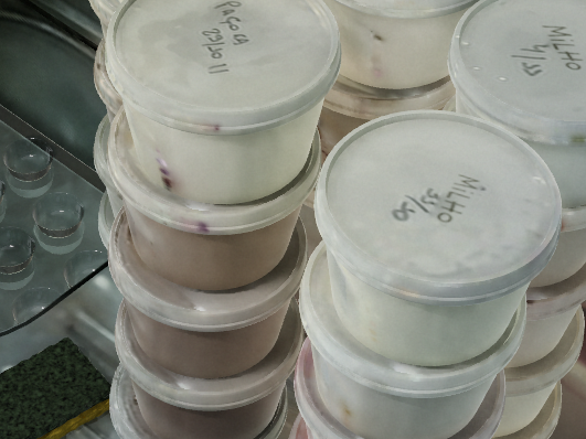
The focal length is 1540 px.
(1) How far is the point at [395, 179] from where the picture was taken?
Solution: 744 millimeters
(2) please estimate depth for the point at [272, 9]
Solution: 818 millimeters
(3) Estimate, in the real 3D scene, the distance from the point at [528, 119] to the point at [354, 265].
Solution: 137 millimeters
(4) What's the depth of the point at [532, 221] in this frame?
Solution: 730 millimeters
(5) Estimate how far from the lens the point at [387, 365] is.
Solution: 761 millimeters
